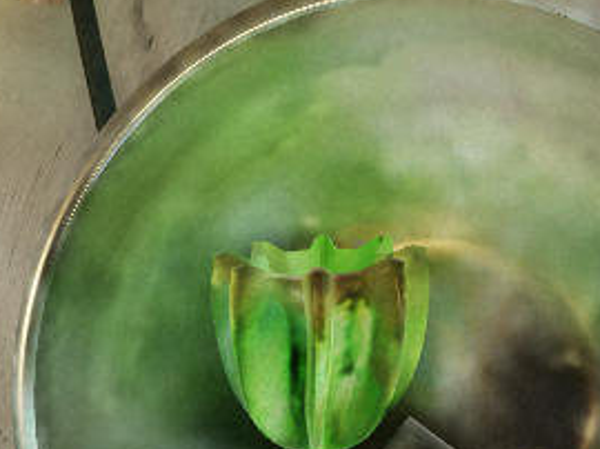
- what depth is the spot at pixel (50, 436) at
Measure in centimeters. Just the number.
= 16.3
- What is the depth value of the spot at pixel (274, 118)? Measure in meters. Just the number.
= 0.182
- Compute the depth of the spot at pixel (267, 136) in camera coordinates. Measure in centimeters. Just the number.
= 18.6
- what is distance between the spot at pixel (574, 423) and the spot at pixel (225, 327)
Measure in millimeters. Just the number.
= 107
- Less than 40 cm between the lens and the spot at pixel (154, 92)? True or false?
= true
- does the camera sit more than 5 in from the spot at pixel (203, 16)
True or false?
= true
